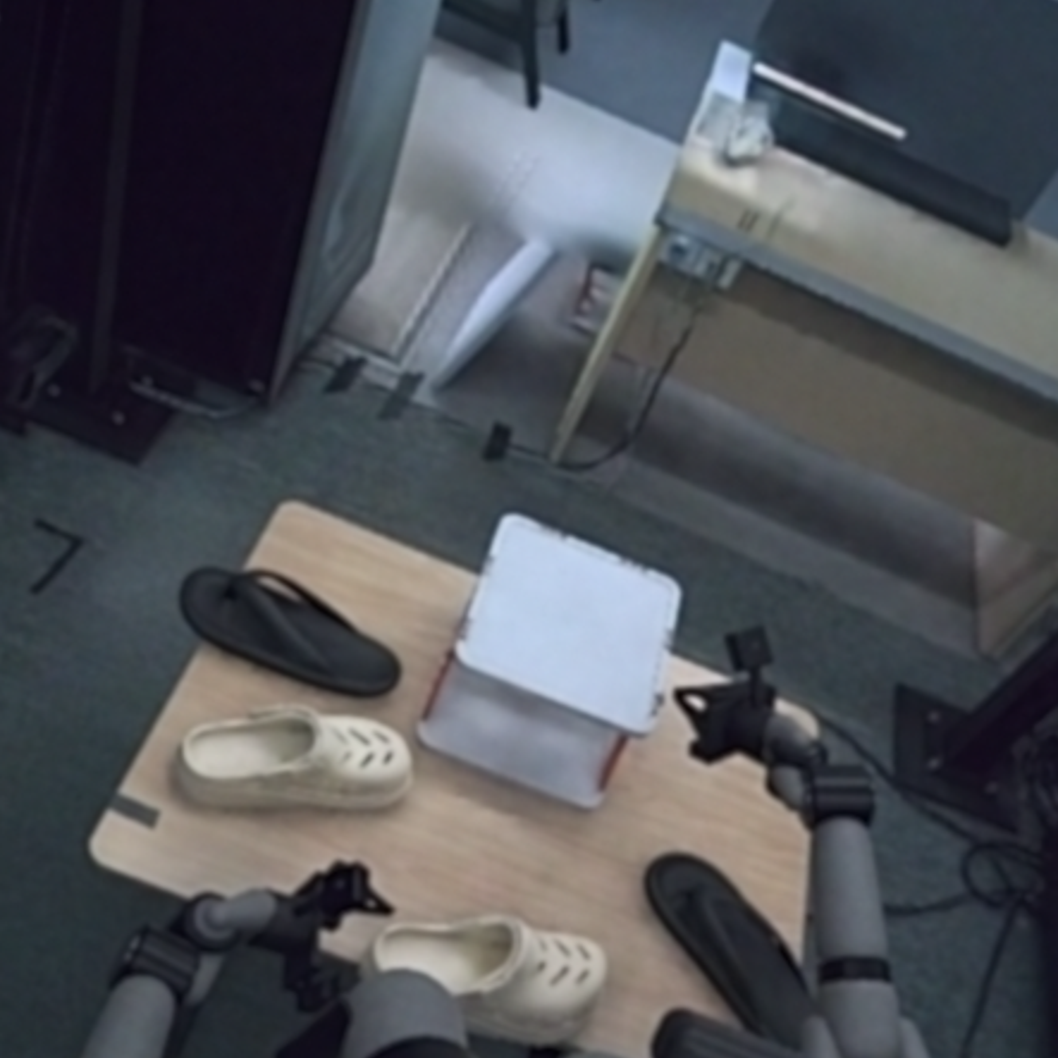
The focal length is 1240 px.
I need the width of the cream clog at [349, 772]. Reply in plain English. Answer: A gripper closing on the cream clog at [349, 772] needs an opening of about 0.12 meters.
For this image, determine the depth of the cream clog at [349, 772]. Reply in plain English. Answer: Along the camera's viewing axis, the cream clog at [349, 772] is 1.36 meters out.
Is the shoe rack at [533, 629] small enough across to fit a 0.18 meters opening? Answer: No.
What's the as-the-crow-flies distance from the cream clog at [349, 772] to the shoe rack at [533, 629]? Reply in plain English. Answer: distance from the cream clog at [349, 772] to the shoe rack at [533, 629] is roughly 0.27 meters
